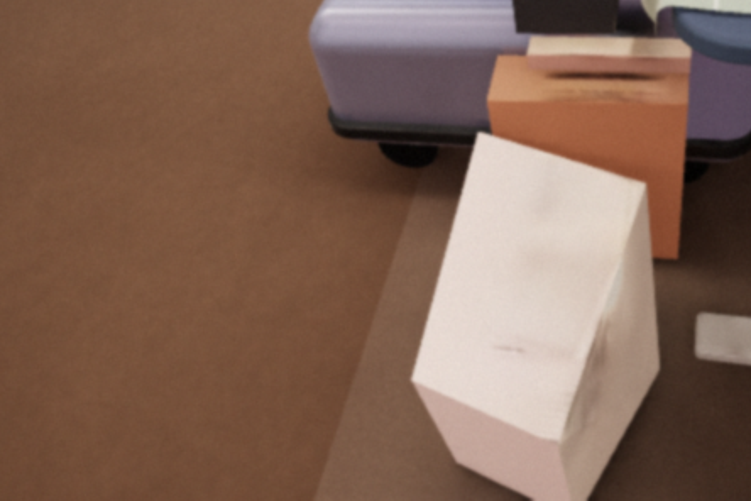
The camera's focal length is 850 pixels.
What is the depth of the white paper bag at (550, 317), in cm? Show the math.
True size ≈ 44.5 cm
Opposite edges: (505, 485), (591, 166)
Size in the image = √((591 - 505)² + (485 - 166)²) = 330 px
Distance = focal length × true size / size in the image = 850 × 44.5 / 330 = 114.6 cm
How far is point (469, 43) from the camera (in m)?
1.329
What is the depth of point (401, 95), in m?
1.448
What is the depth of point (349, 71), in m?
1.440
